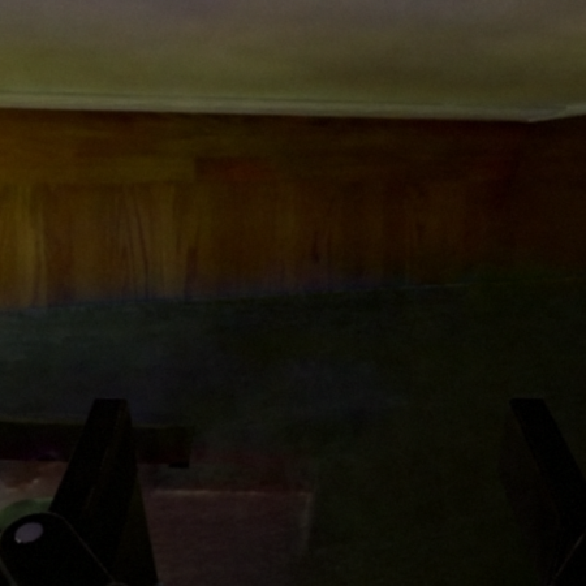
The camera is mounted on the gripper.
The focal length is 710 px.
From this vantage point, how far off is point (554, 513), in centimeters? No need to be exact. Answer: roughly 13 centimeters
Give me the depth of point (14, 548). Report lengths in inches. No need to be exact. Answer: roughly 4 inches
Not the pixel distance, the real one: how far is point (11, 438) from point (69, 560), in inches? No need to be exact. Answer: roughly 52 inches
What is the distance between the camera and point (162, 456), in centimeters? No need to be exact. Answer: roughly 140 centimeters
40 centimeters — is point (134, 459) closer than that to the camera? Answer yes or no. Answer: yes
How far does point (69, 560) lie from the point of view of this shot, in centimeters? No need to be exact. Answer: roughly 11 centimeters
